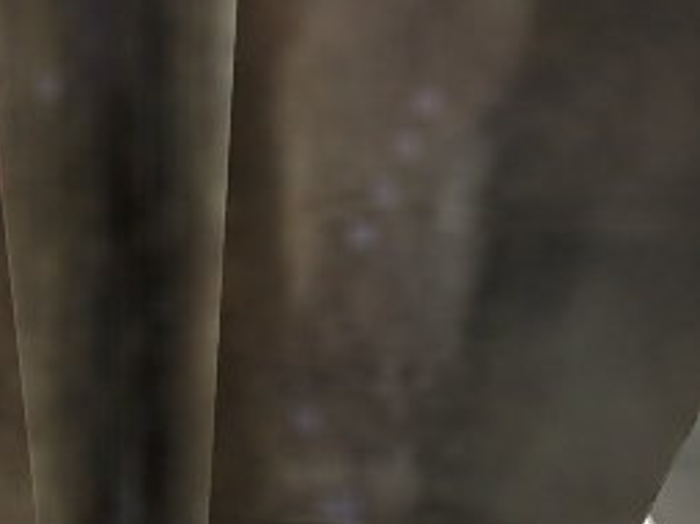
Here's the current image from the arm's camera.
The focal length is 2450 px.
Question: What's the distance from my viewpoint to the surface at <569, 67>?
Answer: 5.8 in

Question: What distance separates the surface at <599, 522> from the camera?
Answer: 8.2 in

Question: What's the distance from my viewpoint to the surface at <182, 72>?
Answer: 3.9 in

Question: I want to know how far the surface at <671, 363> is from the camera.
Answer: 7.1 in

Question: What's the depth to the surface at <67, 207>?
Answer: 4.2 in

